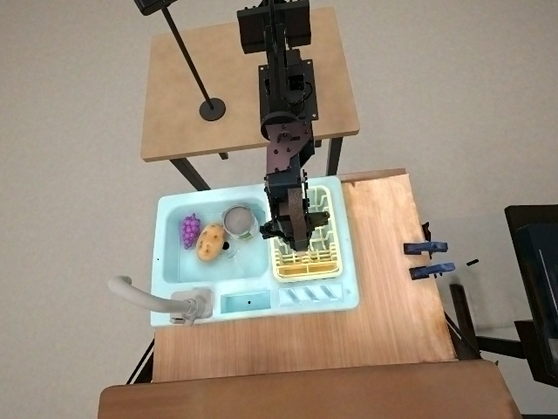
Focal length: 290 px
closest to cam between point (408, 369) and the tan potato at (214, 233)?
Point (408, 369).
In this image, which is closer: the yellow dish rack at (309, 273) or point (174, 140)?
The yellow dish rack at (309, 273).
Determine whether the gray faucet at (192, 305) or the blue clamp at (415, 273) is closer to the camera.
The gray faucet.
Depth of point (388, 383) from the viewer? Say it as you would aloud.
Forty-five centimetres.
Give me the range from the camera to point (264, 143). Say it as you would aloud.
Seventy-seven centimetres.
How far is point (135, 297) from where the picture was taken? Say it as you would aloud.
Thirty-six centimetres.
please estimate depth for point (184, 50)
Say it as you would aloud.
Sixty-two centimetres.
